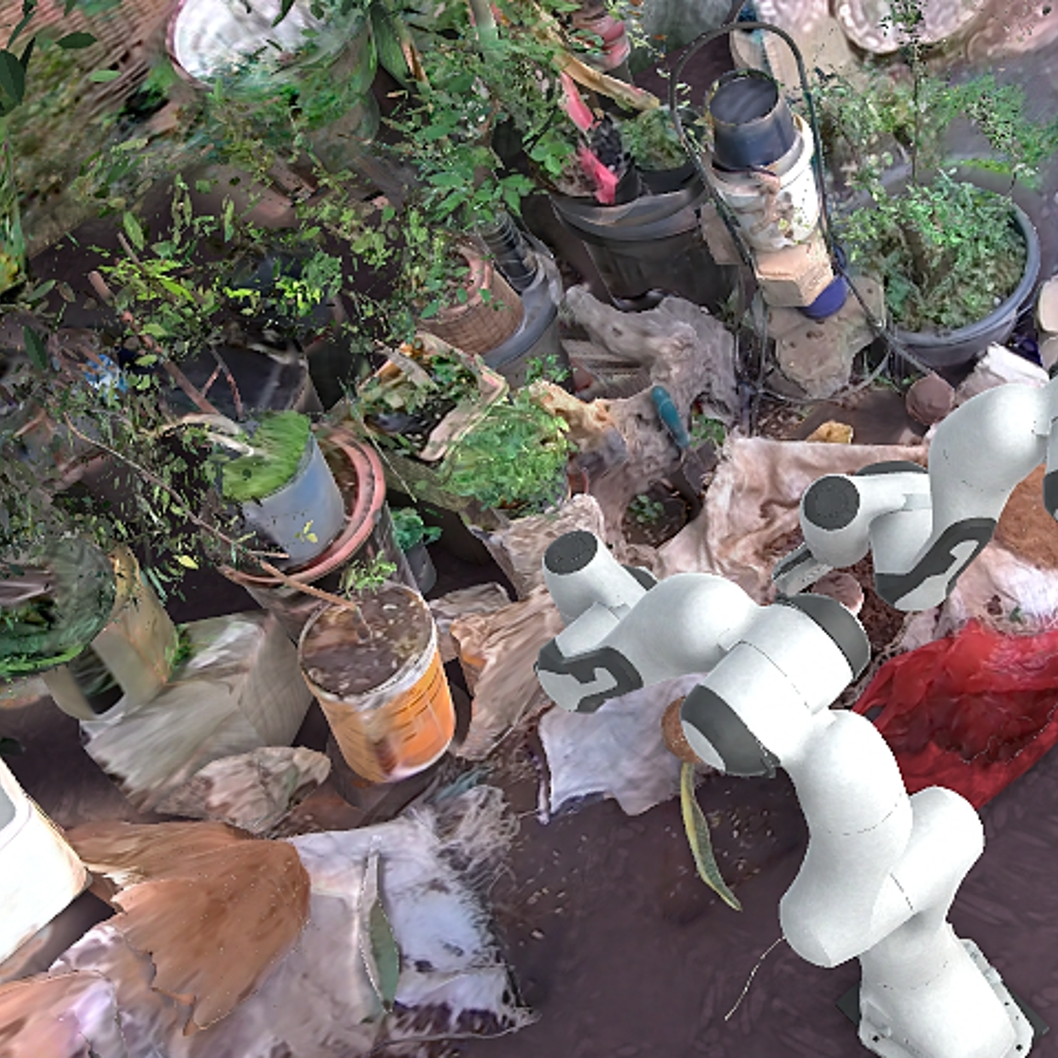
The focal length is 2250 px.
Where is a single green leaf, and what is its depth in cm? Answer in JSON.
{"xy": [389, 964], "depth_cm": 295.9}
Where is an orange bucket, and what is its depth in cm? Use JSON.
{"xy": [378, 724], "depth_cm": 301.7}
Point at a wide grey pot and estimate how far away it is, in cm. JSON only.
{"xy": [940, 258], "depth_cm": 323.0}
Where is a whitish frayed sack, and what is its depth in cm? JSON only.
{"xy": [340, 997], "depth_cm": 296.1}
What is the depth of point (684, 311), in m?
3.231
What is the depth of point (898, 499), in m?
2.760
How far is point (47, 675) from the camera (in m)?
3.022
